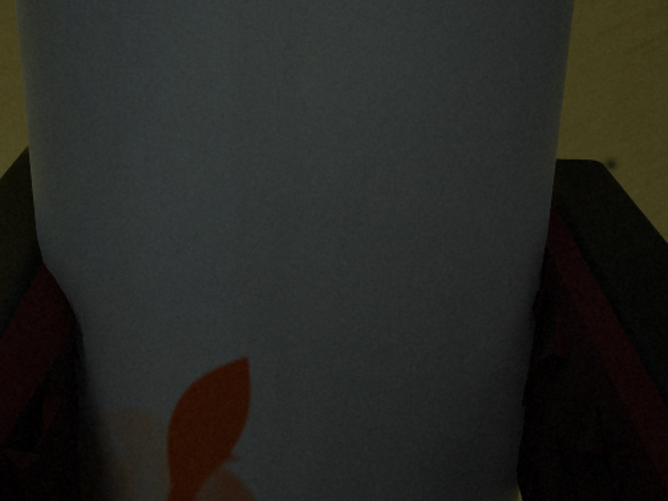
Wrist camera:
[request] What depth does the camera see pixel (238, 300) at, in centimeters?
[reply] That's 4.8 centimeters.
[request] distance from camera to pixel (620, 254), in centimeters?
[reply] Estimated at 5.8 centimeters.
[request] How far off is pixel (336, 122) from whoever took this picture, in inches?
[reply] Estimated at 1.8 inches.
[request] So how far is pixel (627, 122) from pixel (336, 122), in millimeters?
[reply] Approximately 327 millimeters.
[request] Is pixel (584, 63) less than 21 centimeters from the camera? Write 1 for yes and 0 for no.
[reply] 0
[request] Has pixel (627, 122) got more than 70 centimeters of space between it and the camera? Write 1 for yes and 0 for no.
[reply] 0
